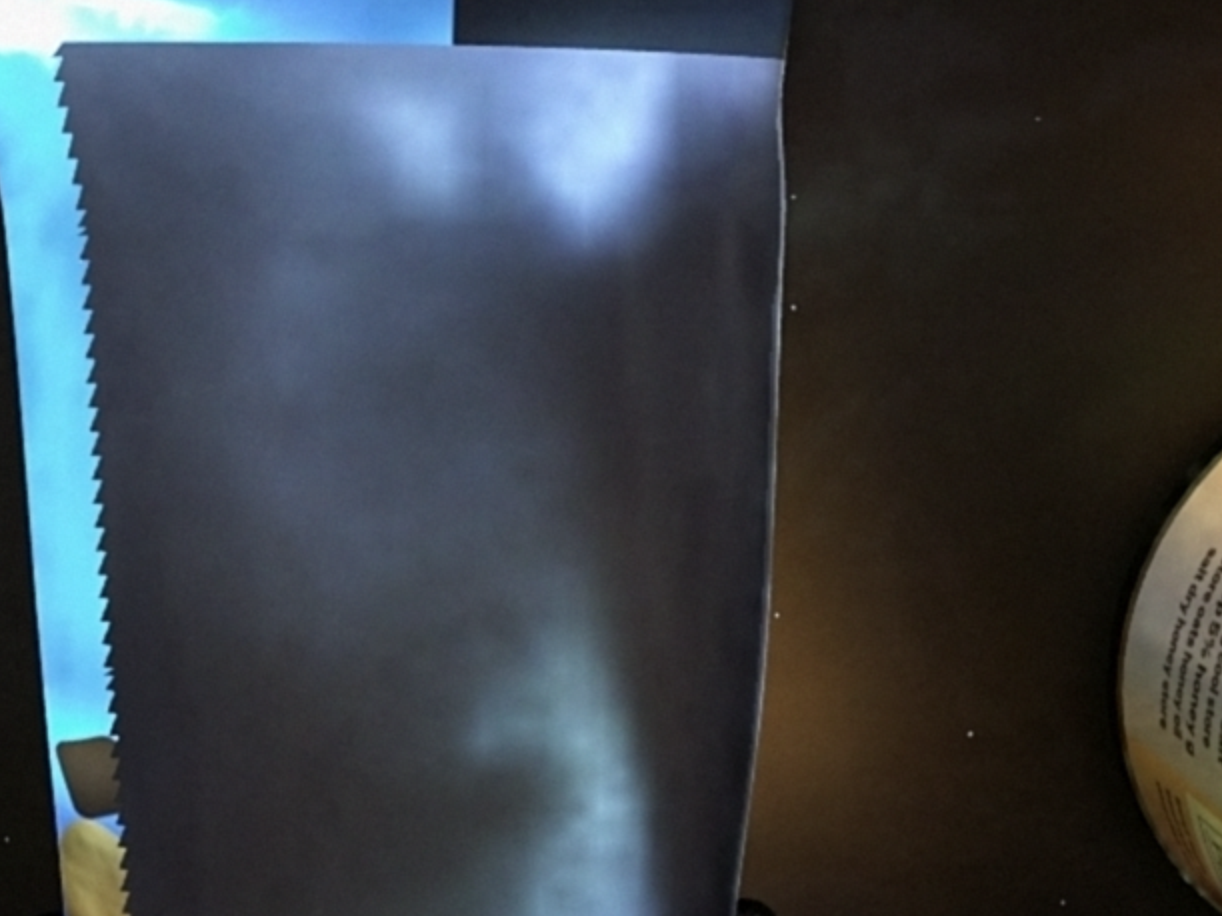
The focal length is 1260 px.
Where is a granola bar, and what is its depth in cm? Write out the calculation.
Location: (231, 135)
Edges: (26, 470), (775, 470)
Span in pixels = 775 - 26 = 749 px
True span: about 4.6 cm
Distance = focal length * true span / span in pixels = 1260 * 4.6 / 749 = 7.7 cm
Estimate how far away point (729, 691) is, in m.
0.08
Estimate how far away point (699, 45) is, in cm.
7.7
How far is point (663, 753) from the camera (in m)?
0.08
